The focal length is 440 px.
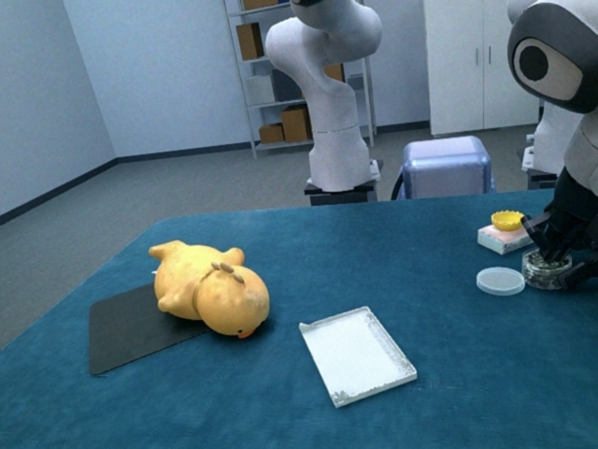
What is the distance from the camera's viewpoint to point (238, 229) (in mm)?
954

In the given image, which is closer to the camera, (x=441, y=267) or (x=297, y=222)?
(x=441, y=267)

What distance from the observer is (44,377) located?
597 millimetres

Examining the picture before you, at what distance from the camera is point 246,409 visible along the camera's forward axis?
48.4 cm

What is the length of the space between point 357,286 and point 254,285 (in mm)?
173

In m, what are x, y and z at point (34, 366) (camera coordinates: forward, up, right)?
(0.624, -0.200, -0.374)

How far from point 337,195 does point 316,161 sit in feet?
0.33

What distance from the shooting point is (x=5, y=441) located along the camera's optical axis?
19.70 inches

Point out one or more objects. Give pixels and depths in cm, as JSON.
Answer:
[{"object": "small box", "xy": [490, 238], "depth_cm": 69.6}, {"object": "white tray", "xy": [362, 355], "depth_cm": 52.5}, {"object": "yellow plush toy", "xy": [177, 283], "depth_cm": 61.1}, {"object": "yellow scalloped container", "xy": [510, 224], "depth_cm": 67.7}]

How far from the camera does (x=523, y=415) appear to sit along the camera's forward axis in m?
0.42

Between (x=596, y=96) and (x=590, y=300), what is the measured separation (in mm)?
290

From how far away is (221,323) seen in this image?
57.1 cm

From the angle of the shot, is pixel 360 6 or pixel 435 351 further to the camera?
pixel 360 6

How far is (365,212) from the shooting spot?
92.1cm

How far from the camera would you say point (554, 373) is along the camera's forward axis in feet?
1.50

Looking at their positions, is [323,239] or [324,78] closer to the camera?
[323,239]

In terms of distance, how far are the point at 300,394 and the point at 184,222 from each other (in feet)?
2.15

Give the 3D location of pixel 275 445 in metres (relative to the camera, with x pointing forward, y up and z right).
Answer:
(0.435, -0.217, -0.023)
